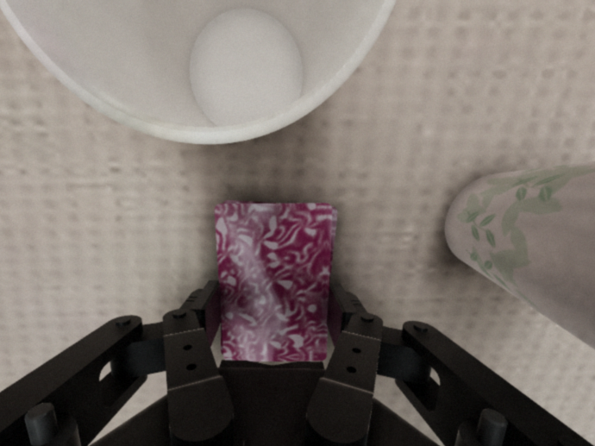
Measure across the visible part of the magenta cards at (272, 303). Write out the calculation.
True span ≈ 8.6 cm
Endpoints: (272, 203), (272, 361)
Apparent span = 361 − 203 = 158 px
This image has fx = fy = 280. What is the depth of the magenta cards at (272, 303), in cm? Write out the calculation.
Depth = focal length × true span ÷ apparent span = 280 × 8.6 ÷ 158 = 15.2 cm
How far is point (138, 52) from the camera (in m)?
0.083
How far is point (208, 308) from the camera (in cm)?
11.9
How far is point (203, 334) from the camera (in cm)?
8.5
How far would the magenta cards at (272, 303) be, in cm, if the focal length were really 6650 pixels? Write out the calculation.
Depth = focal length × true span ÷ apparent span = 6650 × 8.6 ÷ 158 = 362.0 cm
